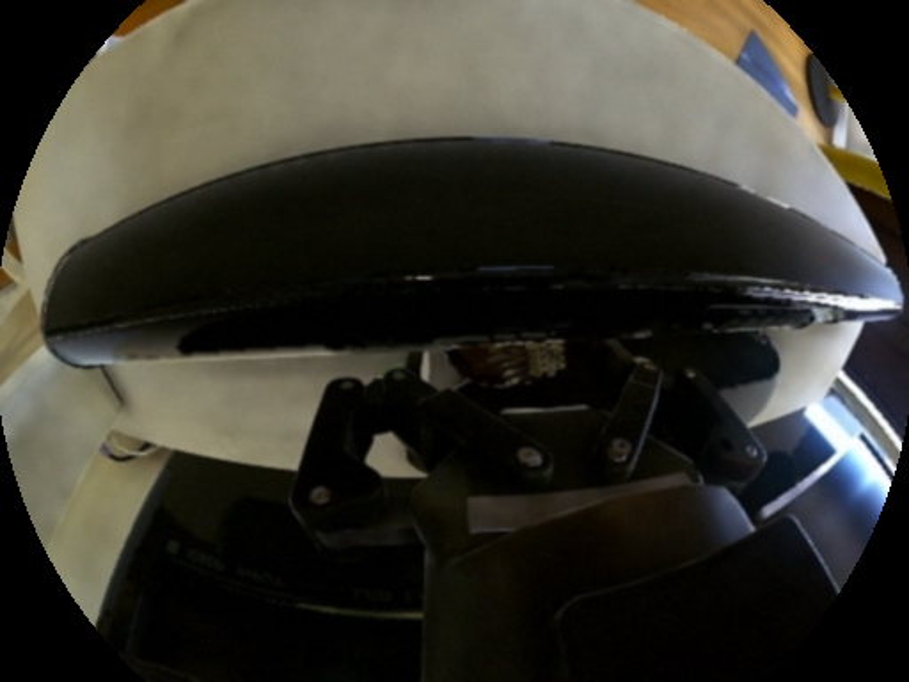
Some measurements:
[request] Relative to the gripper's current aim, how far over and up or down is the point at column 308, row 416, in metres?
[reply] left: 0.13, down: 0.06
[request] Measure how far the point at column 766, row 400 is from the gripper's fingertips. Give it in metres.
[reply] 0.36
[request] Describe the move, relative to the hand, that would put the fingertips at the point at column 283, row 421. Give it in metres.
[reply] left: 0.16, down: 0.07, forward: 0.01
